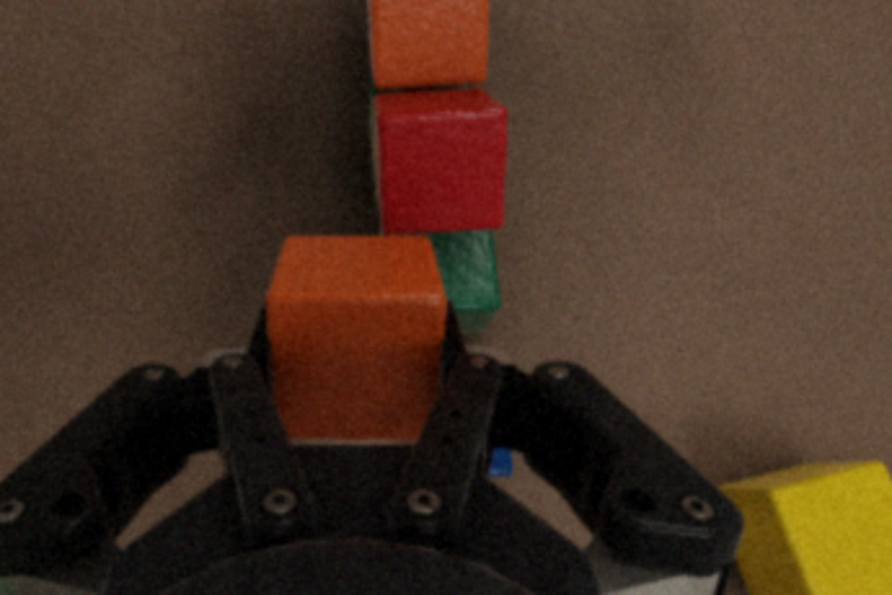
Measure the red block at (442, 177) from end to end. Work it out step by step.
True size ~ 5.9 cm
Edges: (438, 91), (446, 232)
Size in pixels = sqrt((446 - 438)**2 + (232 - 91)**2) = 141 px
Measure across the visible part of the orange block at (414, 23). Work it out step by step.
True size ~ 5.0 cm
Edges: (369, 25), (488, 20)
Size in pixels = sqrt((488 - 369)**2 + (25 - 20)**2) = 119 px
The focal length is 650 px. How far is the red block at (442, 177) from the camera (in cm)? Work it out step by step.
Depth = focal length * true size / size in pixels = 650 * 5.9 / 141 = 27.2 cm
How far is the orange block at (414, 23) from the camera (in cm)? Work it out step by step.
Depth = focal length * true size / size in pixels = 650 * 5.0 / 119 = 27.3 cm
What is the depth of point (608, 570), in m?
0.115
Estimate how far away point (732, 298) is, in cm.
32.6
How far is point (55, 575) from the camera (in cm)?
11.4
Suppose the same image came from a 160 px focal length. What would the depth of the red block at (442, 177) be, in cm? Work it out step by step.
Depth = focal length * true size / size in pixels = 160 * 5.9 / 141 = 6.7 cm
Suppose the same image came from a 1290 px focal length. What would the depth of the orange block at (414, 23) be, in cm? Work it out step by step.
Depth = focal length * true size / size in pixels = 1290 * 5.0 / 119 = 54.2 cm
